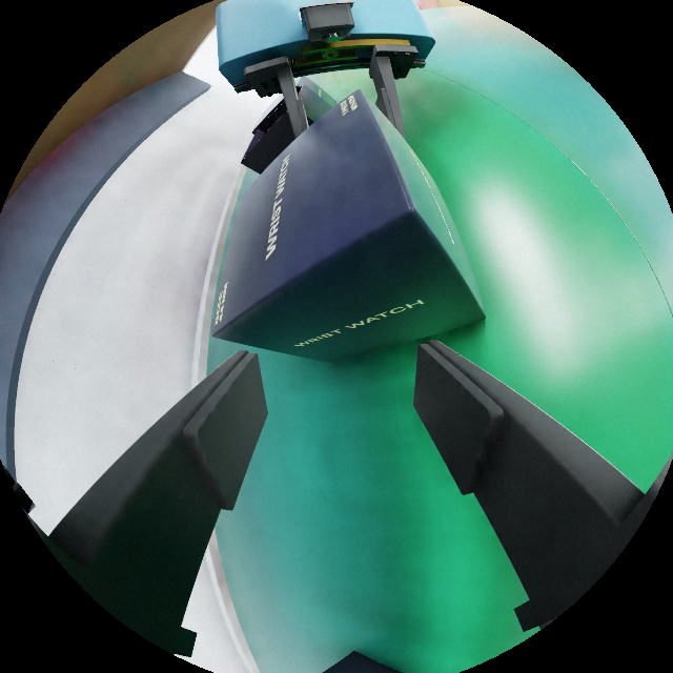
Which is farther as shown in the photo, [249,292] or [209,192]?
[209,192]

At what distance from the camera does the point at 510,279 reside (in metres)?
0.085

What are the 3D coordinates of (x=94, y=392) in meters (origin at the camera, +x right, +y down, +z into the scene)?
(-0.300, 0.070, 0.194)

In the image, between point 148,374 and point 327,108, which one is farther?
point 148,374

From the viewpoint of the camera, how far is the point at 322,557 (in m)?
0.114

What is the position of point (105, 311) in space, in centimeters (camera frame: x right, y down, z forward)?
(-31.5, -3.4, 23.1)

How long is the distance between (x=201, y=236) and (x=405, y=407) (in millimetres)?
457

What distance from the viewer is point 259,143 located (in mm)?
181

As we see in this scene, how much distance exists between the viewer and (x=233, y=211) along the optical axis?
419 mm

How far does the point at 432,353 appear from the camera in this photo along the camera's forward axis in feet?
0.210

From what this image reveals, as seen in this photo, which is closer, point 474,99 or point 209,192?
point 474,99

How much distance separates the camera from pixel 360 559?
0.321 ft

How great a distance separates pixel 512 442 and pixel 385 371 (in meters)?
0.089

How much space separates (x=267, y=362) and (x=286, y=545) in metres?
0.150

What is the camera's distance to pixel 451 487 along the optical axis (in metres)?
0.083

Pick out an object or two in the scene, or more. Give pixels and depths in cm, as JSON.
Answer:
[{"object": "dark navy box", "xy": [358, 257], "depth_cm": 5.2}]

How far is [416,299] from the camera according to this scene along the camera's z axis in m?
0.073

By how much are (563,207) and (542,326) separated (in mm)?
60
